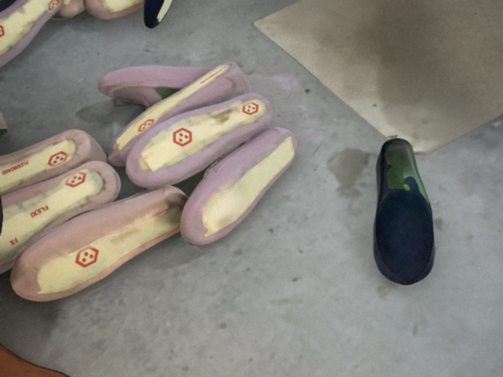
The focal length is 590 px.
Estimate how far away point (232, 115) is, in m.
0.90
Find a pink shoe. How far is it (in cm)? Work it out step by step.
Pixel: (126, 237)
Edge pixels: (14, 291), (182, 190)
Span in the image = √((182 - 14)² + (291 - 190)²) = 196 px
Physical span ≈ 25.2 cm
Distance = focal length × physical span / span in the image = 590 × 25.2 / 196 = 75.9 cm
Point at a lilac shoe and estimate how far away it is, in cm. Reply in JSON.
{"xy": [203, 221], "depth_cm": 79.9}
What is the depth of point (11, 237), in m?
0.79
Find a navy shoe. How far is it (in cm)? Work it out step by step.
Pixel: (399, 228)
Edge pixels: (376, 211), (432, 211)
Span in the image = 432 - 376 = 56 px
Physical span ≈ 7.5 cm
Distance = focal length × physical span / span in the image = 590 × 7.5 / 56 = 79.0 cm
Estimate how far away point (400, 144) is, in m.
0.88
